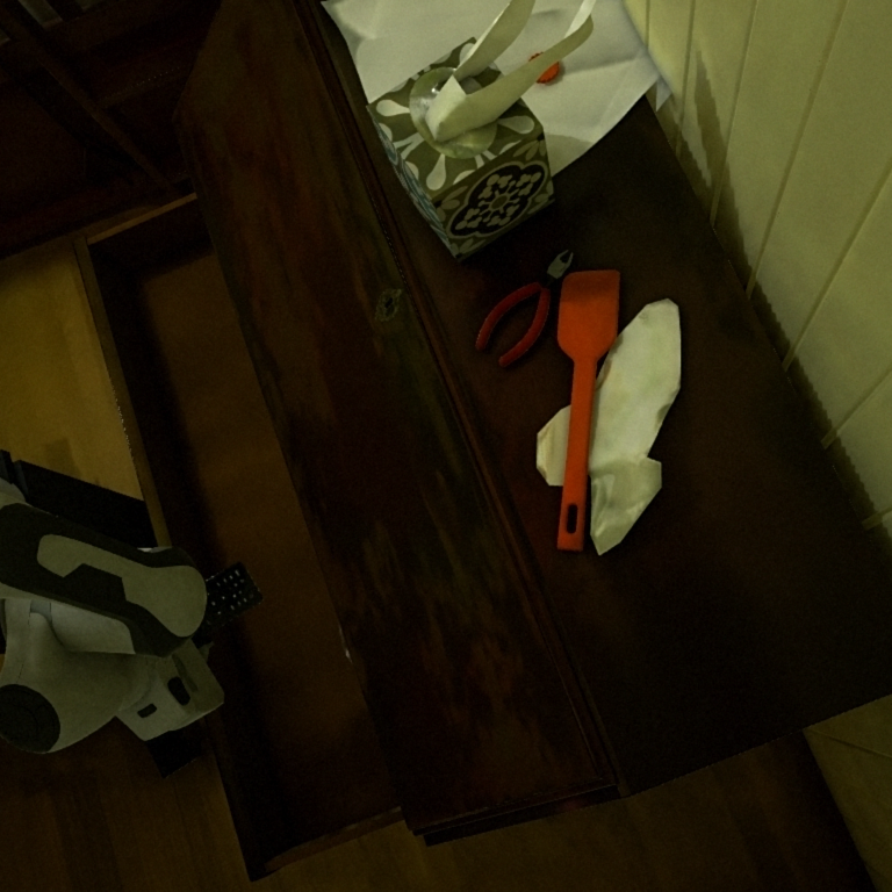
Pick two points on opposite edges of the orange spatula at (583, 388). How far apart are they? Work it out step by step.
Actual size ~ 25.8 cm
Opposite edges: (574, 550), (591, 270)
Size in the image = sqrt((591 - 574)**2 + (550 - 270)**2) = 281 px
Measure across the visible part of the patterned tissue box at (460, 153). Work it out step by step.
Actual size ~ 12.6 cm
Opposite edges: (405, 189), (529, 108)
Size in the image = sqrt((529 - 405)**2 + (189 - 108)**2) = 148 px
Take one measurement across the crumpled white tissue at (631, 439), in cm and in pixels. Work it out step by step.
Actual size ~ 21.7 cm
Opposite edges: (622, 539), (645, 306)
Size in the image = sqrt((645 - 622)**2 + (539 - 306)**2) = 234 px
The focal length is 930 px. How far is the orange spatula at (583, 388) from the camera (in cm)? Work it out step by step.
Distance = focal length * actual size / size in the image = 930 * 25.8 / 281 = 85.4 cm
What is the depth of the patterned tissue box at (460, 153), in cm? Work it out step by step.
Distance = focal length * actual size / size in the image = 930 * 12.6 / 148 = 79.2 cm
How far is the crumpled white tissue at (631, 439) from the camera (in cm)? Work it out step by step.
Distance = focal length * actual size / size in the image = 930 * 21.7 / 234 = 86.2 cm
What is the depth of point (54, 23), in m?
1.678
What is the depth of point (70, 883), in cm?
186.7
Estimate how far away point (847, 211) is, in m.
0.625
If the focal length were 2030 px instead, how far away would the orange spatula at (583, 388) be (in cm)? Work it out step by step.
Distance = focal length * actual size / size in the image = 2030 * 25.8 / 281 = 186.4 cm
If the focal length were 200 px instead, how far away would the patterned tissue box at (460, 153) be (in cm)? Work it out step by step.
Distance = focal length * actual size / size in the image = 200 * 12.6 / 148 = 17.0 cm
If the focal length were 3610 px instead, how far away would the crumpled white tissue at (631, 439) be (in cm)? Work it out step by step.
Distance = focal length * actual size / size in the image = 3610 * 21.7 / 234 = 334.8 cm
